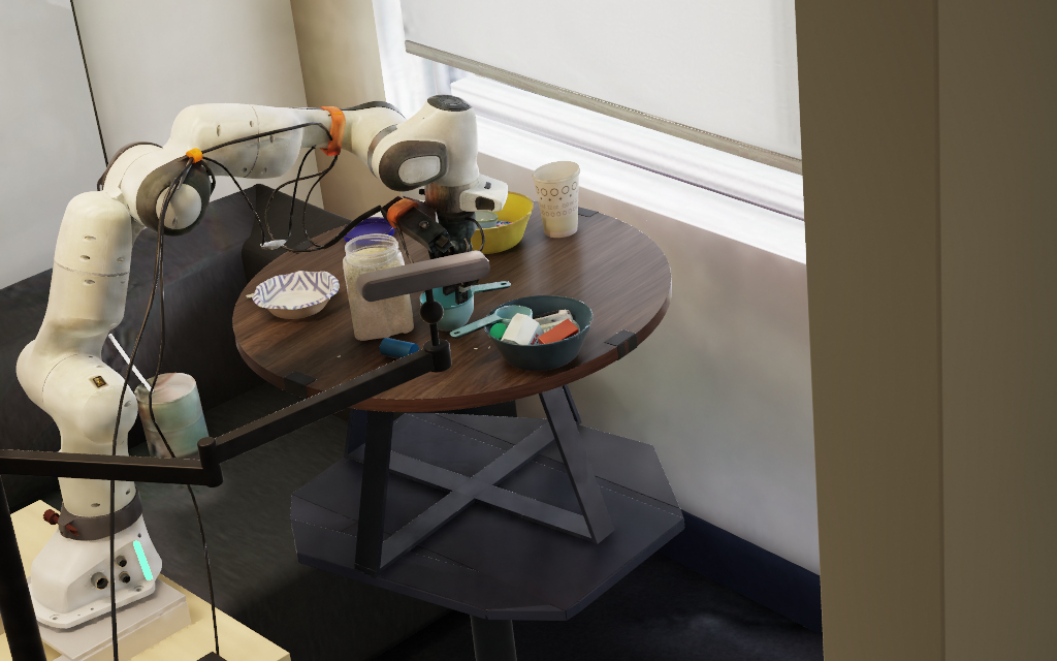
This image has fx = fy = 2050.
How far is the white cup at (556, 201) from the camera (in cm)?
377.6
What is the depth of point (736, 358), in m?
4.235
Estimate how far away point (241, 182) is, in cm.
505.8
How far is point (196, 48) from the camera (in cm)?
485.9
